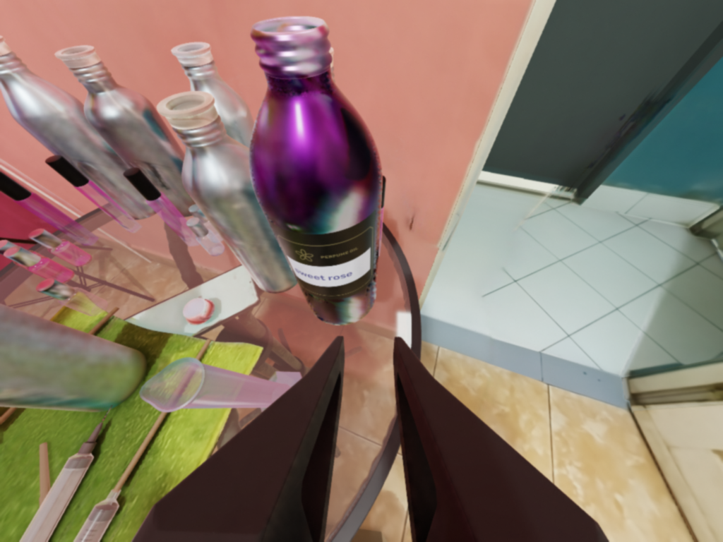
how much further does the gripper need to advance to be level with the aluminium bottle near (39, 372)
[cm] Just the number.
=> 3.4
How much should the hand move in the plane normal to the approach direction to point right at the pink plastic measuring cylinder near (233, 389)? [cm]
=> left by 8.0 / down by 4.5
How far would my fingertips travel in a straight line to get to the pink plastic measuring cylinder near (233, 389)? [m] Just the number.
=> 0.092
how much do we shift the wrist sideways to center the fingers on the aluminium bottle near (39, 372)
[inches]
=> left by 9.8
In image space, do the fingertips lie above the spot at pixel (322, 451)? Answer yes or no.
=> Yes.
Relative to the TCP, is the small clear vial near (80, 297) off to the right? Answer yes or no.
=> No.
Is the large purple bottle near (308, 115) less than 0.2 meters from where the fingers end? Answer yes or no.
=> Yes.
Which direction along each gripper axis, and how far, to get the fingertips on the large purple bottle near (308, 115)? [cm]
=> left by 3.2 / up by 9.7 / forward by 5.7
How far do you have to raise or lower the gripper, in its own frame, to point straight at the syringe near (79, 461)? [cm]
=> down by 16.6
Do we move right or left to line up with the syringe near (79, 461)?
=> left
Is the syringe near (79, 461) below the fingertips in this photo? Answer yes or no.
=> Yes.
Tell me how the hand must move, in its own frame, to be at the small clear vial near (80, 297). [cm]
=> left by 34.2 / down by 7.4 / forward by 14.3
